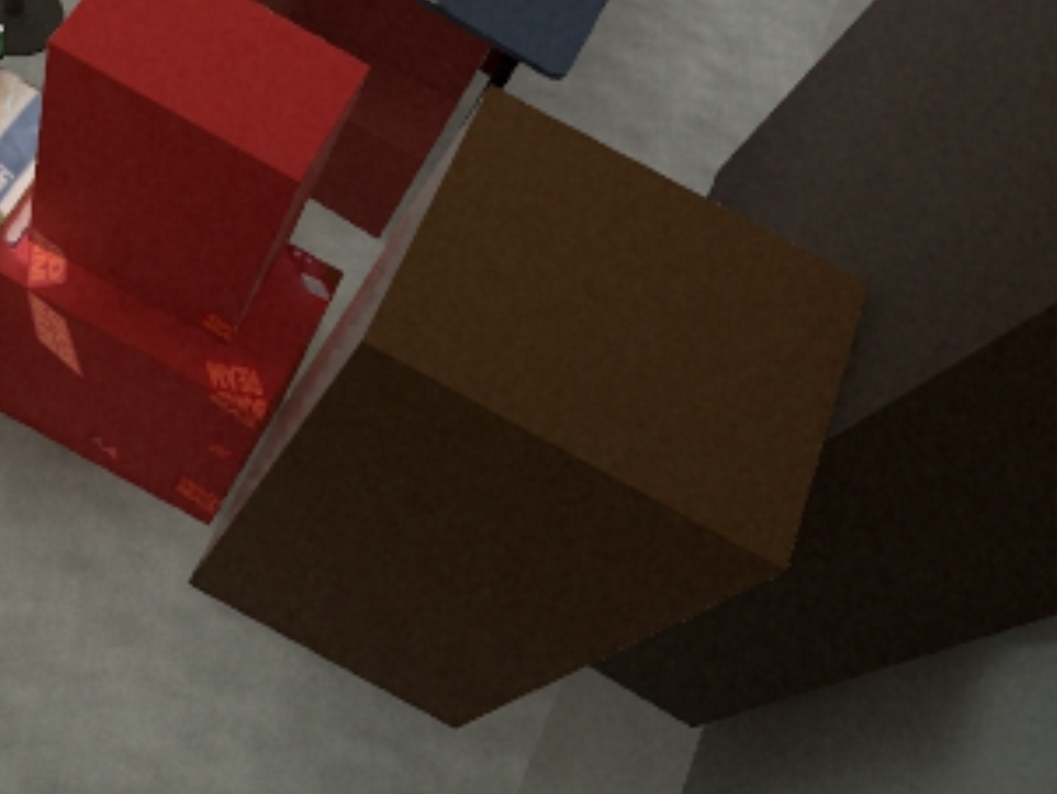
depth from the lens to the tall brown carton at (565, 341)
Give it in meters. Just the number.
1.62
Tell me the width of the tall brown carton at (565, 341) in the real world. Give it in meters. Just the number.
0.71
